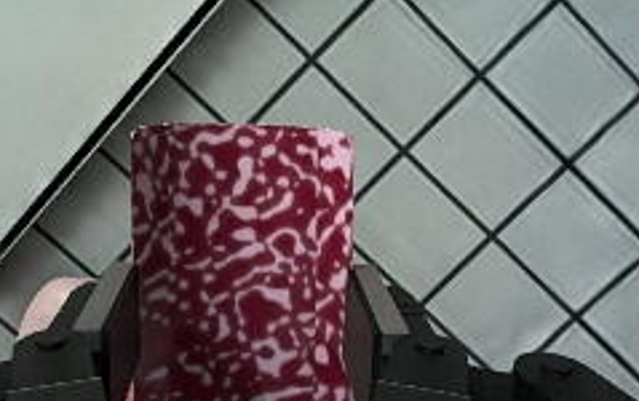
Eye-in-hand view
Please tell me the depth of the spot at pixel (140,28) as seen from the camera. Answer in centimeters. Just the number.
21.9
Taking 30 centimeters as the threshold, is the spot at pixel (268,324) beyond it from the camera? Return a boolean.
false
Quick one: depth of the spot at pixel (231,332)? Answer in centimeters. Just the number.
16.1
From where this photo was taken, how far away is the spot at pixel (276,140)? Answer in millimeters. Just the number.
148
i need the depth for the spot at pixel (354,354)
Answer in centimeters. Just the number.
14.1
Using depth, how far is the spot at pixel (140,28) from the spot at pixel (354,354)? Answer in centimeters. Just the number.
13.8
